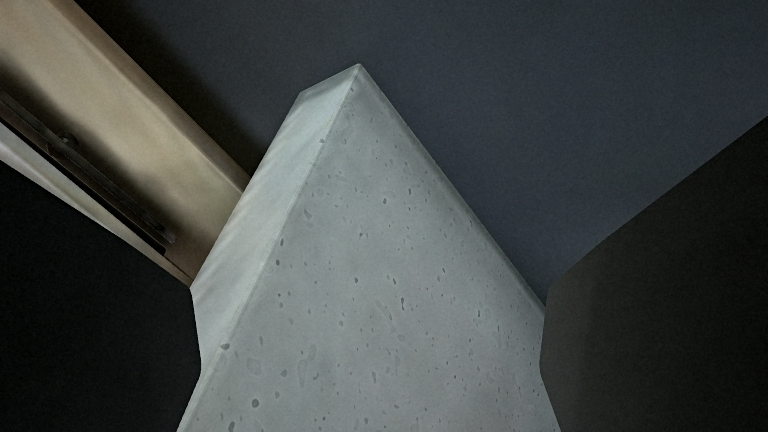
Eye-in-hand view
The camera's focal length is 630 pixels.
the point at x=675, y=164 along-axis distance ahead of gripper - 19.9 centimetres
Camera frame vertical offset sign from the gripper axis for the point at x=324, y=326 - down
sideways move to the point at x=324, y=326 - 1.9 centimetres to the left
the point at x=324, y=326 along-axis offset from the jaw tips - 12.5 centimetres
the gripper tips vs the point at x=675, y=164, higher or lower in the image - lower
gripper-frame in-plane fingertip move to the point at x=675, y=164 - 12.9 centimetres to the right, 4.8 centimetres down
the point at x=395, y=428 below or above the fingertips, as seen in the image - below
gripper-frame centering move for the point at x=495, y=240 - 6.2 centimetres to the right, 10.7 centimetres down
